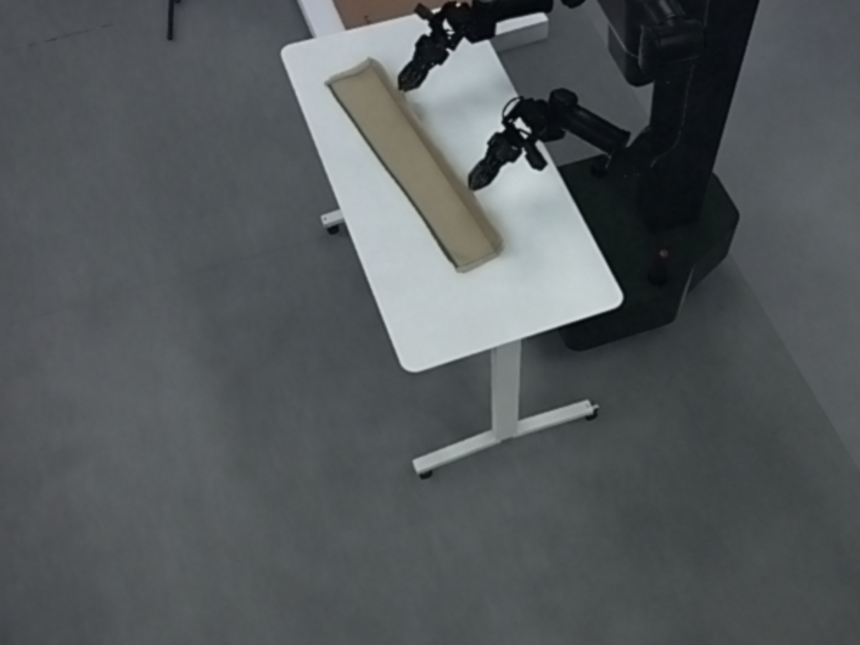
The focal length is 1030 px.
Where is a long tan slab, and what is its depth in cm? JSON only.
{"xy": [455, 203], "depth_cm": 278.5}
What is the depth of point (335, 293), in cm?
357.2
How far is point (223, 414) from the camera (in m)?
3.330
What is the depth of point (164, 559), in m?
3.088
